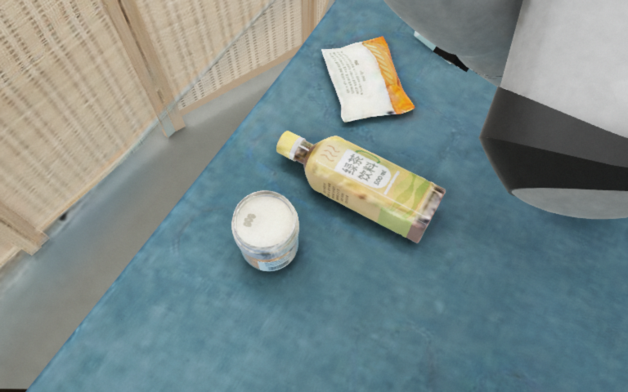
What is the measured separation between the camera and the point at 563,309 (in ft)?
1.900

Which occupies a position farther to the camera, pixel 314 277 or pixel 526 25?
pixel 314 277

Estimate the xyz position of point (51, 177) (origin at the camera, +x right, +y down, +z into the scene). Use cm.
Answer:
(-64.9, -4.5, 127.0)

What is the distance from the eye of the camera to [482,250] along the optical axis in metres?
0.609

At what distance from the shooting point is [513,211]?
632mm

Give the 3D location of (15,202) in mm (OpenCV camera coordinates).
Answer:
(-712, 15, 1228)

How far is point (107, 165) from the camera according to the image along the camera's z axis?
55.67 inches

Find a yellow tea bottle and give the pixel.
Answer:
[404, 197]

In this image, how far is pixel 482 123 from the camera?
68.7cm

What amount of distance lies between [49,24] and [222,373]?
2.651ft

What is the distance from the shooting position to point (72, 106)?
1.179 metres

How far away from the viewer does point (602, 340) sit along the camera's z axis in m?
0.564

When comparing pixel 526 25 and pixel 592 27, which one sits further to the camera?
pixel 526 25

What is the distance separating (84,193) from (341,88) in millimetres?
994

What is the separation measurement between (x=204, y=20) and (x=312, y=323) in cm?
96.0

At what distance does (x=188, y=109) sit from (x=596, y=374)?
4.144ft

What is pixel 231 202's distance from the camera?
0.637 m

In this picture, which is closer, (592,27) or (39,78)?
(592,27)
